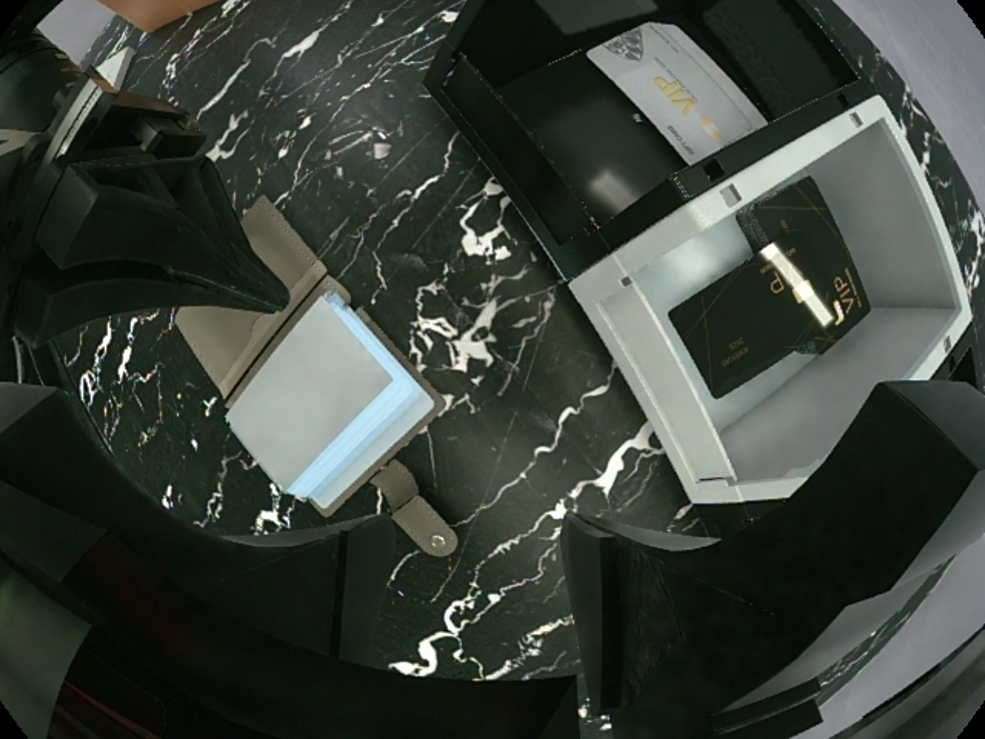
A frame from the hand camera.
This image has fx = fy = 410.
Prompt: Give me the fingertip distance to the grey card holder at (357, 399). In m, please. Just the number.
Response: 0.096

Prompt: The silver card at (641, 65): nearer than 0.1 m to the end effector's fingertips?
Response: no

Prompt: Project the fingertip-to-black card at (790, 287) vector onto the approach axis: how long is it (m)? Just the number.
Response: 0.079

Prompt: What's the horizontal offset of the black card at (790, 287) from the tool tip in this view (m)? Just the number. Positive means left.
Response: -0.153

Prompt: How far does the hand need to go straight ahead to be even with the surface at (120, 284) (m)? Just the number.
Response: 0.006

